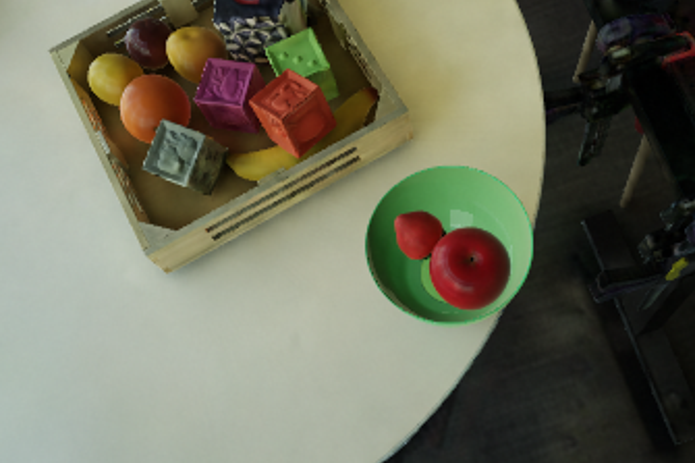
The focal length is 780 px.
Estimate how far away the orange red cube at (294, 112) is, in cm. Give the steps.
Real span ≈ 7.3 cm
Edge pixels: (270, 83), (318, 141)
Span in the image = √((318 - 270)² + (141 - 83)²) = 75 px
Distance = focal length × real span / span in the image = 780 × 7.3 / 75 = 75.9 cm
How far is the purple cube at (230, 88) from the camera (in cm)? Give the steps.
Real span ≈ 7.4 cm
Edge pixels: (225, 128), (235, 60)
Span in the image = √((235 - 225)² + (128 - 60)²) = 69 px
Distance = focal length × real span / span in the image = 780 × 7.4 / 69 = 83.7 cm
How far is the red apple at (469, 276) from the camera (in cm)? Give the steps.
Real span ≈ 7.5 cm
Edge pixels: (469, 226), (469, 308)
Span in the image = 308 - 226 = 82 px
Distance = focal length × real span / span in the image = 780 × 7.5 / 82 = 71.3 cm
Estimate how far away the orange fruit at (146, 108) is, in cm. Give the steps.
Real span ≈ 7.0 cm
Edge pixels: (122, 120), (183, 91)
Span in the image = √((183 - 122)² + (120 - 91)²) = 68 px
Distance = focal length × real span / span in the image = 780 × 7.0 / 68 = 80.3 cm
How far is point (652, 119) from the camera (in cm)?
84.3
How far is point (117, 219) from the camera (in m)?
0.844
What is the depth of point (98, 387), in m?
0.791
